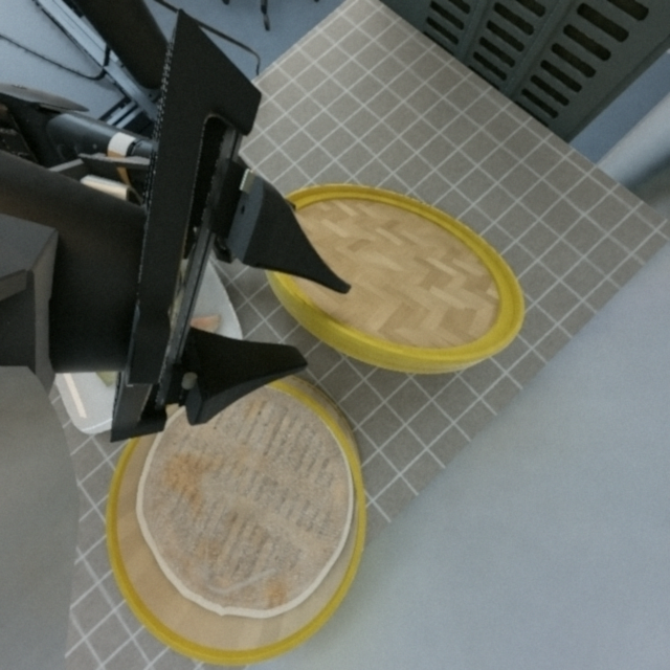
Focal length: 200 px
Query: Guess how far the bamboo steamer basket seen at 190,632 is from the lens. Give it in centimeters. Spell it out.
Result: twenty centimetres
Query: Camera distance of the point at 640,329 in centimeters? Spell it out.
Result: twenty-one centimetres
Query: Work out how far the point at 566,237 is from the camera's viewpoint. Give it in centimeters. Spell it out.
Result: twenty-nine centimetres
